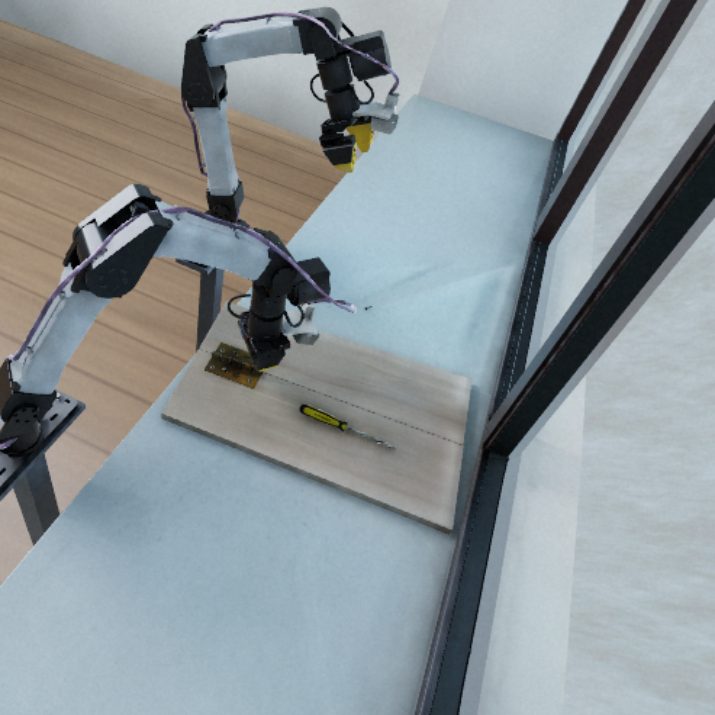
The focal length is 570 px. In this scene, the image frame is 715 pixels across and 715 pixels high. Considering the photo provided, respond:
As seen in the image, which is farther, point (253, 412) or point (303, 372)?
point (303, 372)

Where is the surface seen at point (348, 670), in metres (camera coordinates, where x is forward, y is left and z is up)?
(0.803, 0.015, -0.407)

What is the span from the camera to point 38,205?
229.5 centimetres

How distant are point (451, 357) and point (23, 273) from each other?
66.63 inches

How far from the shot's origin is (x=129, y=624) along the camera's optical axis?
76.5cm

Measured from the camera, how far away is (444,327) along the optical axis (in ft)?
4.27

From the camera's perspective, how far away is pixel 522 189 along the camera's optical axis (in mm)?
1830

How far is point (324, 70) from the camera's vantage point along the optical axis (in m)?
0.96

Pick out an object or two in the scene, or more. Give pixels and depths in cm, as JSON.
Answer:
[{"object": "light wooden board", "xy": [424, 405], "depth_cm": 111.2}]

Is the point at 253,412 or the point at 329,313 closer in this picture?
the point at 253,412

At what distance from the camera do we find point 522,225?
5.501 feet

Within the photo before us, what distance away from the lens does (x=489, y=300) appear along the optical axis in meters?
1.40

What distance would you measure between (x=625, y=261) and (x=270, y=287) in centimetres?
47.9

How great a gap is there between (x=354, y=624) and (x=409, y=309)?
68.3 cm

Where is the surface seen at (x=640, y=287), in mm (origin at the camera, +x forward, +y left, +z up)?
(760, -358, 93)

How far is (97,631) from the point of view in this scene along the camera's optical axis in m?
0.75

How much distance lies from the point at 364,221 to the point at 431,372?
1.749 feet

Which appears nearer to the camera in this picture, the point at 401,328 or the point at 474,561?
the point at 474,561
